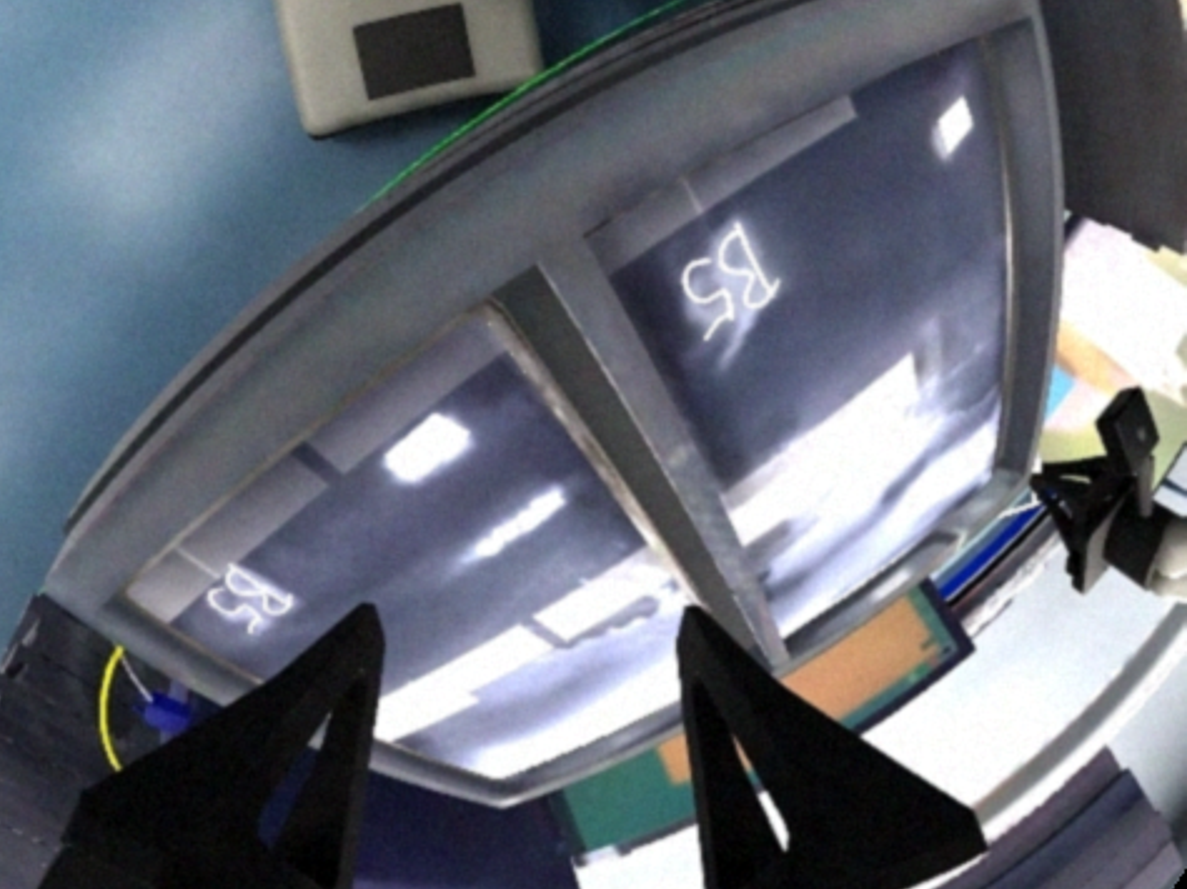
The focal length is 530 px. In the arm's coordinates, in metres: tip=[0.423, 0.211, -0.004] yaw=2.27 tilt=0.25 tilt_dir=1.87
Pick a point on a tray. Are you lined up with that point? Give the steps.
Tray: at (732, 91)
Going straight down, the gripper lands at: (491, 478)
Gap right in the image: about 0.057 m
Gap up in the image: about 0.106 m
Image right, in the arm's axes = (cos(yaw), sin(yaw)) = (cos(2.27), sin(2.27)) = (-0.644, 0.765)
Image up, in the arm's axes = (-sin(yaw), cos(yaw)) = (-0.765, -0.644)
Move = gap right * image right + gap up * image up = 0.057 * (-0.644, 0.765) + 0.106 * (-0.765, -0.644) = (-0.118, -0.025) m
Target = tip + move = (0.423, 0.211) + (-0.118, -0.025) = (0.305, 0.186) m
Distance to move = sqrt((-0.118)^2 + (-0.025)^2) = 0.121 m
Lined up (within 0.02 m)? 0.121 >= 0.02, so no
